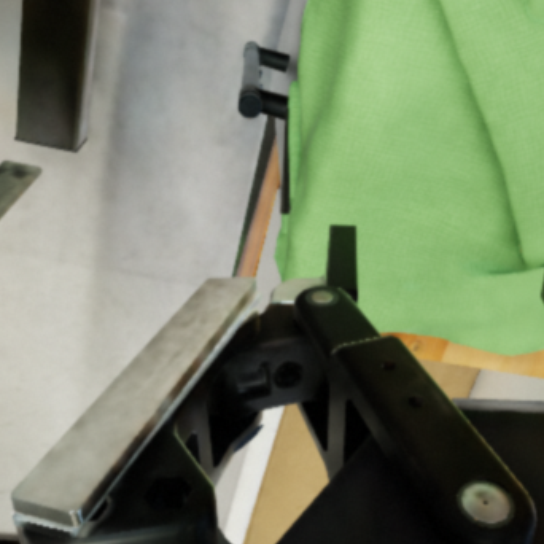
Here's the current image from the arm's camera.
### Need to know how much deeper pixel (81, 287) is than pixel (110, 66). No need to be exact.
Approximately 15 cm.

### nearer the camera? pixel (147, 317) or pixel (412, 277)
Pixel (412, 277).

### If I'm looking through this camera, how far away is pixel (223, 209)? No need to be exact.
Approximately 86 cm.

